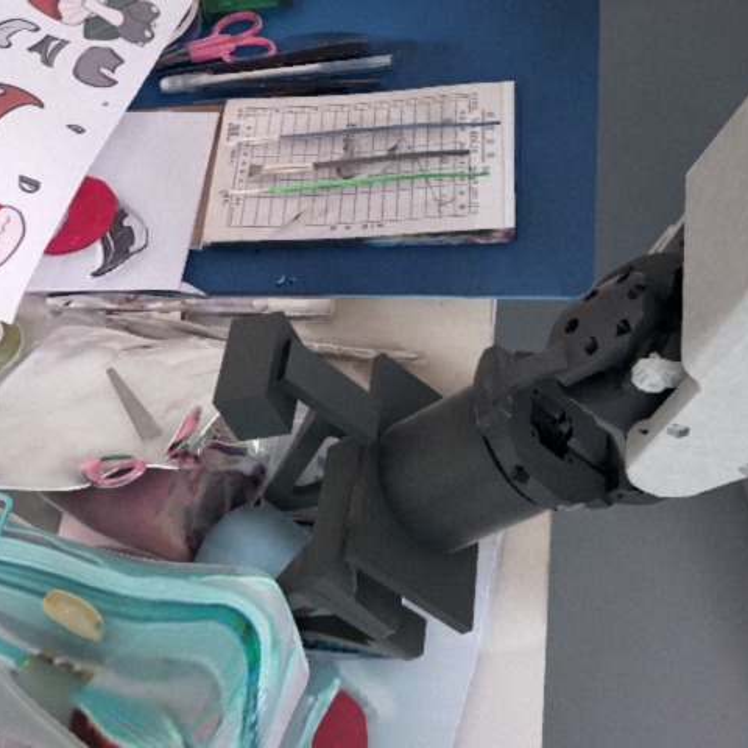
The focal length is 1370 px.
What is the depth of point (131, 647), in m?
0.522
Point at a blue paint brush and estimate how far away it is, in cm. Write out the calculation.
Position in the image: (234, 141)
Edges: (229, 142), (499, 121)
Span in the image = sqrt((499 - 229)**2 + (142 - 121)**2) = 271 px
Actual span ~ 15.9 cm
Depth = focal length * actual span / span in the image = 1370 * 15.9 / 271 = 80.4 cm
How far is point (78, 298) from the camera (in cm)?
76.1
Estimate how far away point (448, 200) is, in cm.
75.7
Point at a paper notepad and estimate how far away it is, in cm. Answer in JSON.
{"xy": [474, 215], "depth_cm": 74.6}
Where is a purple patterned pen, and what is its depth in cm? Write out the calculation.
Position in the image: (287, 304)
Edges: (46, 299), (333, 308)
Span in the image = sqrt((333 - 46)**2 + (308 - 299)**2) = 287 px
Actual span ~ 16.2 cm
Depth = focal length * actual span / span in the image = 1370 * 16.2 / 287 = 77.3 cm
